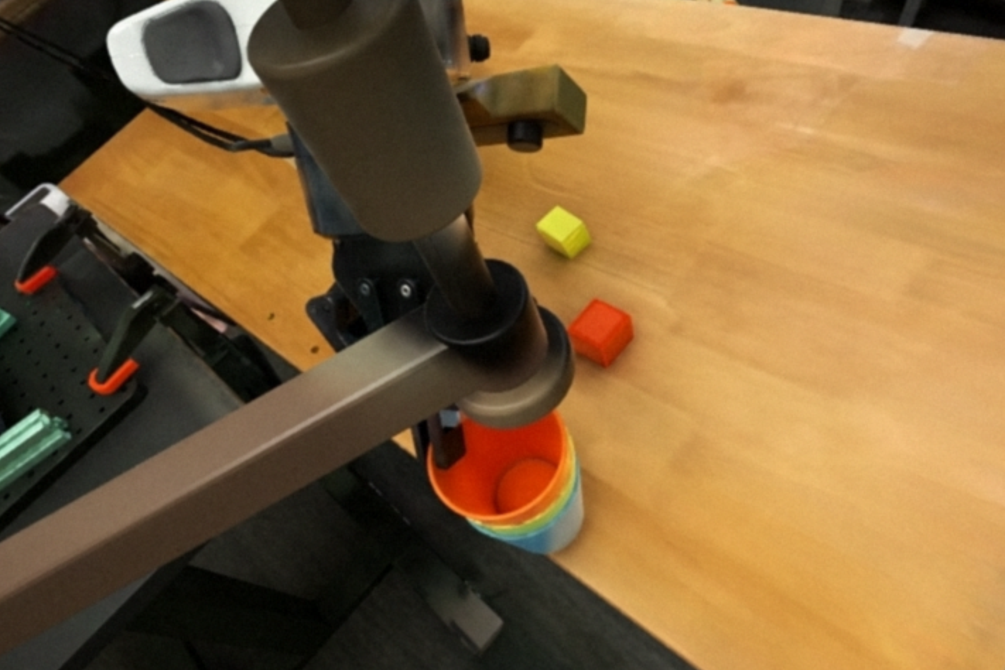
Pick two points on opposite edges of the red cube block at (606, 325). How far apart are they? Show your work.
True size ≈ 4.6 cm
Edges: (582, 354), (620, 310)
Apparent size = √((620 - 582)² + (354 - 310)²) = 58 px
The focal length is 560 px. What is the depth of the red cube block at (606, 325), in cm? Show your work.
Distance from the camera = focal length · true size / apparent size = 560 · 4.6 / 58 = 44.4 cm
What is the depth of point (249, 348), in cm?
112.6
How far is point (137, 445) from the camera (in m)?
0.481
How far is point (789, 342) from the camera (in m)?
0.416
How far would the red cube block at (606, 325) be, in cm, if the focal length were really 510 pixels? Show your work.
Distance from the camera = focal length · true size / apparent size = 510 · 4.6 / 58 = 40.4 cm
